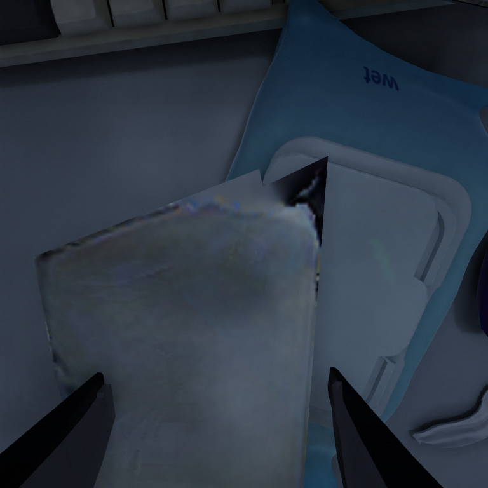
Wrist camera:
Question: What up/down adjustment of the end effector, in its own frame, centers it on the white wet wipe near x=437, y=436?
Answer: down by 11.5cm

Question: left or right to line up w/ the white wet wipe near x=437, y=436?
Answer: right

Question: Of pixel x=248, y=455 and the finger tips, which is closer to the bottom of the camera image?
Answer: pixel x=248, y=455

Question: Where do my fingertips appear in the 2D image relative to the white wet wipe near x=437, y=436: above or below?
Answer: above

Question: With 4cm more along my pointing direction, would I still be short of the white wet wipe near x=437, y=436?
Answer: yes

